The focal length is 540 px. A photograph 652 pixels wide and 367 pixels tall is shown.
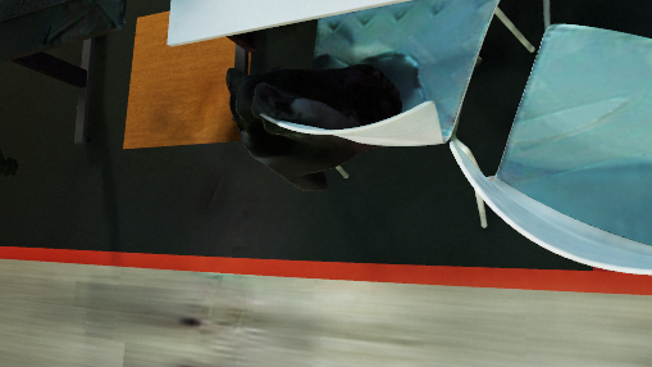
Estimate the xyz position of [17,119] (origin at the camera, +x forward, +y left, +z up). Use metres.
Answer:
(2.692, 1.561, 0.321)

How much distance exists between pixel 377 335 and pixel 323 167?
684mm

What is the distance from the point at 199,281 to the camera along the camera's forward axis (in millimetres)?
2077

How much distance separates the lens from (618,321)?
1.495 metres

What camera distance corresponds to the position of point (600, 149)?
1151mm

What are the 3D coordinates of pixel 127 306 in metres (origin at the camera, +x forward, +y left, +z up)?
(2.203, 0.817, -0.503)

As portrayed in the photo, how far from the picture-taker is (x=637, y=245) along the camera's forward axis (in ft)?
3.563

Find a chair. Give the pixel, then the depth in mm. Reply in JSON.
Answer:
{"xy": [605, 195], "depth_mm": 1139}

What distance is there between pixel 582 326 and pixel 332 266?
0.771 metres

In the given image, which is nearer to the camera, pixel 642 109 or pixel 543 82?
pixel 642 109

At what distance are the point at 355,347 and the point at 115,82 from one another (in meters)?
1.592

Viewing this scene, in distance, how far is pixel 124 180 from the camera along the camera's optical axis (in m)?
2.322

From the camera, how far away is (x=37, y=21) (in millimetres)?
1429

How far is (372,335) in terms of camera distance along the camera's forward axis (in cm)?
176.5

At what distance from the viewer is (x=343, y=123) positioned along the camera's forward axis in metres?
1.241

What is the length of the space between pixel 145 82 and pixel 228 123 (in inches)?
20.07

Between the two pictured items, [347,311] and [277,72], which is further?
[347,311]

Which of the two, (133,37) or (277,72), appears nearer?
(277,72)
